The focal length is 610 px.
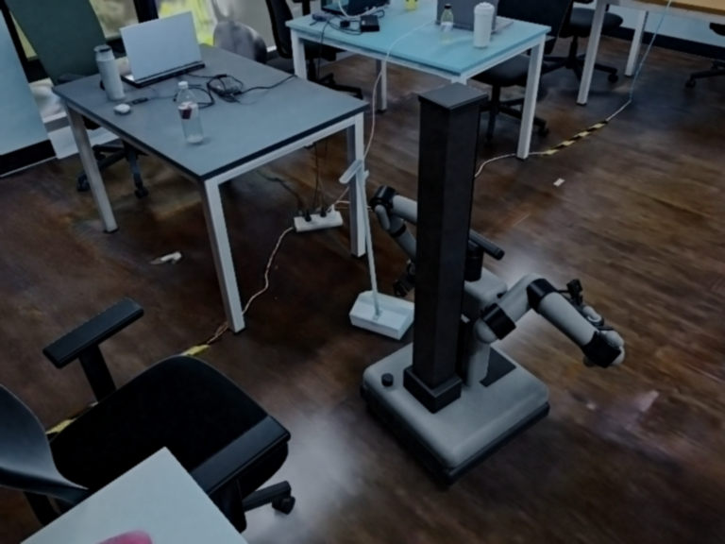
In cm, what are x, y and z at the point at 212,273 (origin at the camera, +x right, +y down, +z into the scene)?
(-71.5, 0.7, 289.8)

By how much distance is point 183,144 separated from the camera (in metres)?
2.243

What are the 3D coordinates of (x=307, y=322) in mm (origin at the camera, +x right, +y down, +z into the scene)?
(-237, 217, 2605)

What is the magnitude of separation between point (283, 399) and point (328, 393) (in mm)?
168

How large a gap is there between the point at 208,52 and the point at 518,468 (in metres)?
2.425

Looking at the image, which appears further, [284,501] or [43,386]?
[43,386]

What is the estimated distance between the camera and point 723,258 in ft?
9.404

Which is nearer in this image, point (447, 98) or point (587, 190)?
point (447, 98)

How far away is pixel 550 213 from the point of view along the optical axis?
321.3 centimetres

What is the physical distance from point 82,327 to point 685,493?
187.8 centimetres

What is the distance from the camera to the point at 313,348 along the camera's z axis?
248.3 centimetres

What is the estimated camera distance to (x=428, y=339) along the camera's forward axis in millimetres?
1828

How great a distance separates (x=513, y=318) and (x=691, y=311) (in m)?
1.290

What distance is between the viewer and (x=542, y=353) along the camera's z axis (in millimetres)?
2418

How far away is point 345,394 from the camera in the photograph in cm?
228.5

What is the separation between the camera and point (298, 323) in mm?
2602

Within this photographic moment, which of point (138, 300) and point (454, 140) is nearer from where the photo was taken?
point (454, 140)
